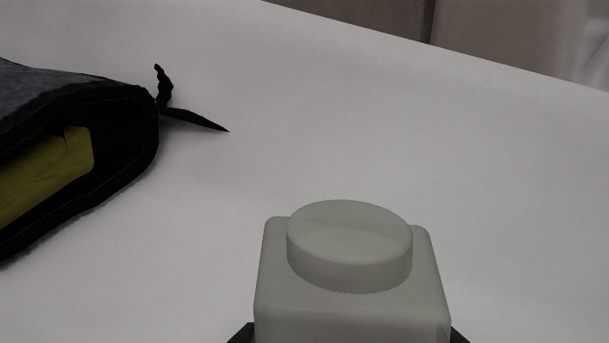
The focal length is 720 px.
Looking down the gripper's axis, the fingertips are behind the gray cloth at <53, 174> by 7.8 cm.
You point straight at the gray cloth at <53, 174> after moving 8.1 cm to the left and 0.6 cm up.
